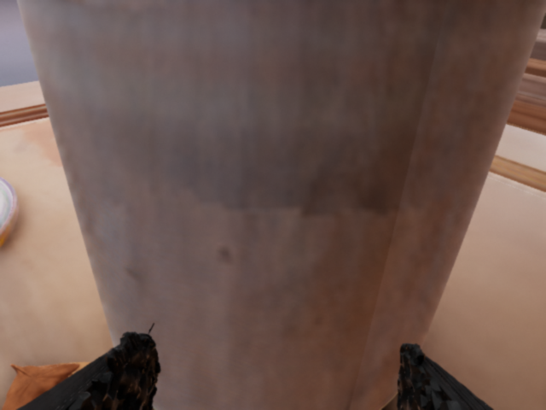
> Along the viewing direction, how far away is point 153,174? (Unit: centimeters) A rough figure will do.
~10cm.
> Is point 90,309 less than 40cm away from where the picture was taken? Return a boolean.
True
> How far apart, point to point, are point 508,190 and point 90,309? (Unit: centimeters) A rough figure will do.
~34cm.
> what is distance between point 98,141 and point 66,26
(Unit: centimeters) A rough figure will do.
~3cm.
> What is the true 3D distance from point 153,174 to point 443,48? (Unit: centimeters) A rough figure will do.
~7cm.
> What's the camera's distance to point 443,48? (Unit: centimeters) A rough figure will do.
~9cm.
